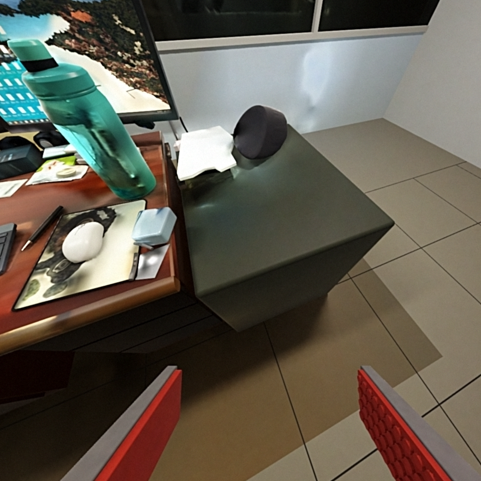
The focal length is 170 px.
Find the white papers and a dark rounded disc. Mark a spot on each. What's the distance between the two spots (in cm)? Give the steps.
White papers: pixel (213, 141), depth ≈ 67.1 cm
Dark rounded disc: pixel (265, 125), depth ≈ 64.9 cm
Difference across the image ≈ 20.7 cm
Depth difference = 67.1 − 64.9 = 2.2 cm
Straight-line distance = √(difference across the image² + depth difference²) = √(20.7² + 2.2²) = 20.8 cm
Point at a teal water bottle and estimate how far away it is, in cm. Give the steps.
Location: (80, 127)
Opposite edges: (66, 139), (111, 106)
Size in the image = √((111 − 66)² + (139 − 106)²) = 56 px
Physical size ≈ 11.2 cm
Distance = focal length × physical size ÷ size in the image = 170 × 11.2 ÷ 56 = 34.0 cm
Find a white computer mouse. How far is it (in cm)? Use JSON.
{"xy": [73, 248], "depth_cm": 35.2}
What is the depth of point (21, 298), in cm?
32.1
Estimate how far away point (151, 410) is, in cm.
6.2
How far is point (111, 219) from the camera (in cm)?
43.5
